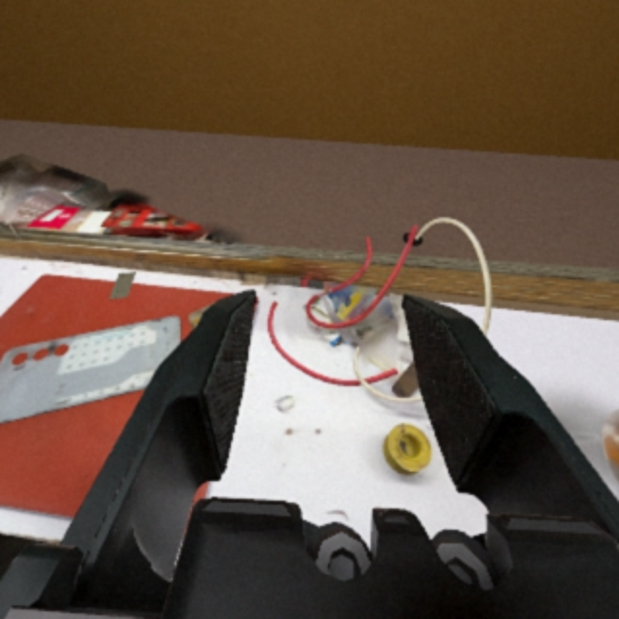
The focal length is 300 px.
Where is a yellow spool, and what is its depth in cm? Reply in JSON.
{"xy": [410, 445], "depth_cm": 23.3}
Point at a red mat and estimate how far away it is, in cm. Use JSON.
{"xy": [55, 451], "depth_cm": 23.0}
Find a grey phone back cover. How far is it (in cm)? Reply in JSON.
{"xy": [47, 385], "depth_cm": 26.4}
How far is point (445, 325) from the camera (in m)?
0.072
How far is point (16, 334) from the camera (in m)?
0.299
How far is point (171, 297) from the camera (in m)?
0.332
